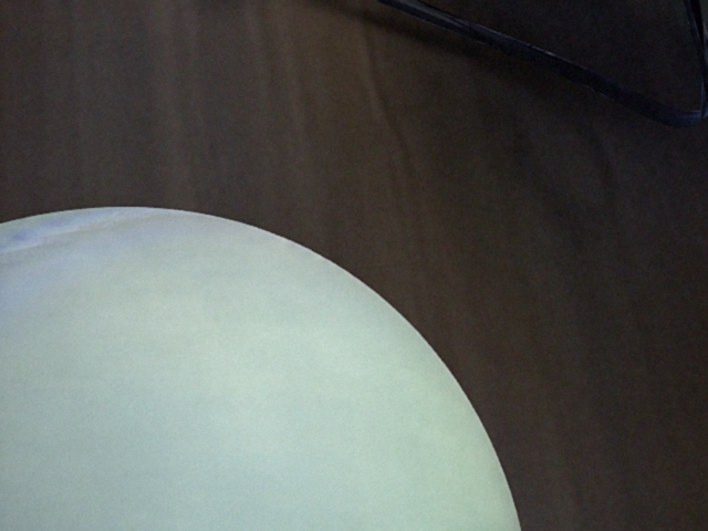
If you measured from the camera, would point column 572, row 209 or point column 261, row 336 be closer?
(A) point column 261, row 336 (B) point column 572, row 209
A
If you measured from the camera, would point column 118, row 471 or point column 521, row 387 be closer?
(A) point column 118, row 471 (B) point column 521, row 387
A
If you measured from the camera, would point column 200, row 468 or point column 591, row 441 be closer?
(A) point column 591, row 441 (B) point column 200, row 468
B
